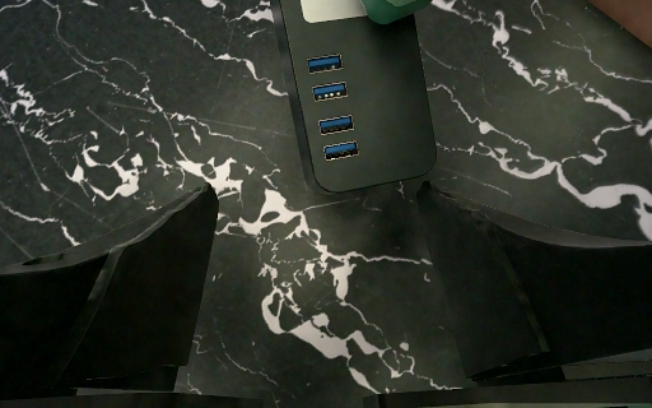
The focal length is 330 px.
Which of the point at [633, 109] and the point at [176, 281] is the camera farther from?

the point at [633, 109]

Check whether the distance from the camera to the point at [234, 207] exceeds 9.6 cm.

yes

Work out how far the point at [424, 36] is from the camera's viewpoint. Round it.

19 cm

